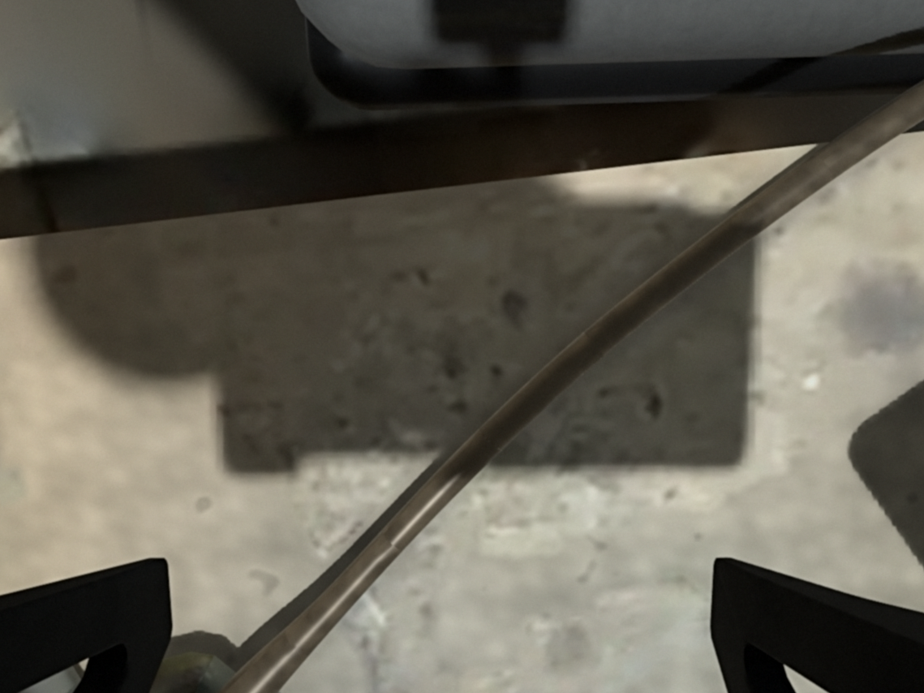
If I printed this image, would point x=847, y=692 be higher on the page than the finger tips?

No.

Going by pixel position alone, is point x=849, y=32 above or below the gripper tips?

Above.

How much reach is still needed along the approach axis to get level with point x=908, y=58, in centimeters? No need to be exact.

21 centimeters.

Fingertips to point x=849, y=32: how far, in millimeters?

226 millimeters.

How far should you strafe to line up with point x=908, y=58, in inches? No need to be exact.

8 inches to the right.

